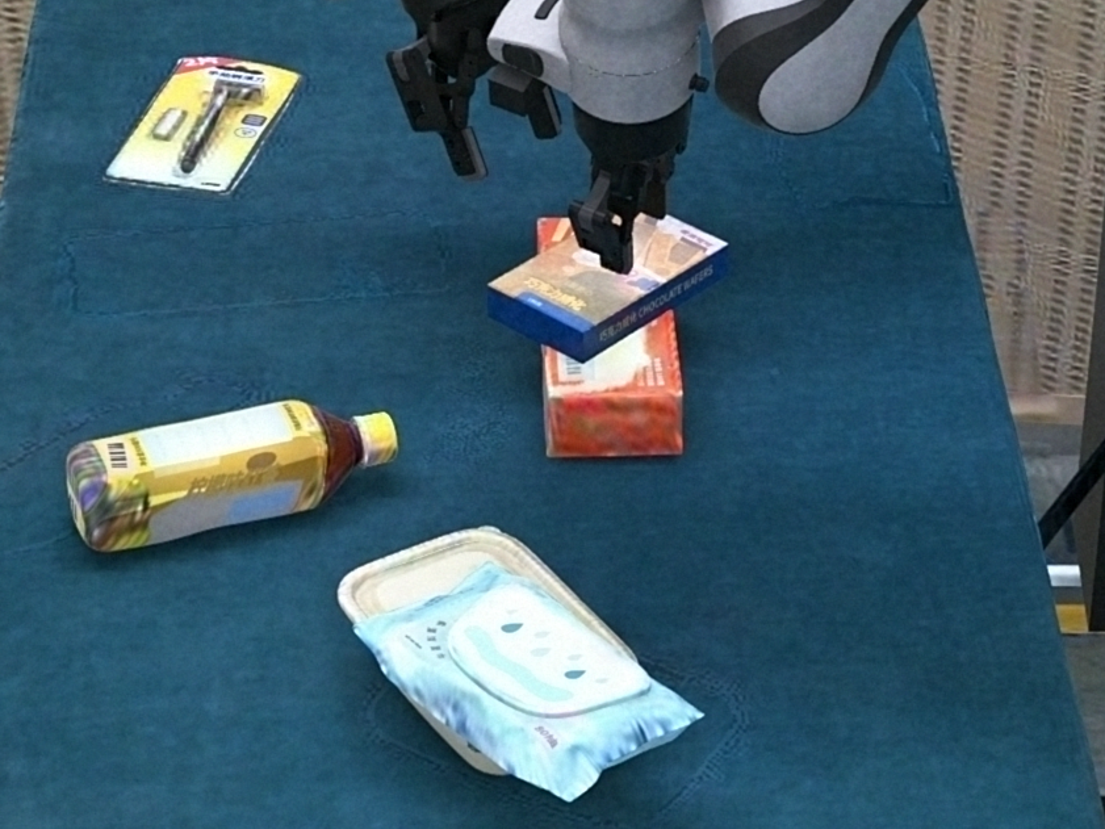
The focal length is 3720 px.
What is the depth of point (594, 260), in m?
2.558
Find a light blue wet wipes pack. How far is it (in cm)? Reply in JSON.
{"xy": [518, 656], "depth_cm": 217.2}
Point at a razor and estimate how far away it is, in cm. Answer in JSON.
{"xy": [193, 129], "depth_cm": 283.3}
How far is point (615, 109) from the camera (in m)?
2.298
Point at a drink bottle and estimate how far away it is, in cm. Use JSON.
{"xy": [143, 467], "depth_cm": 236.8}
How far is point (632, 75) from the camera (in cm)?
227.2
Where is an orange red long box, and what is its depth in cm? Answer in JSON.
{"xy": [589, 419], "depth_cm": 247.5}
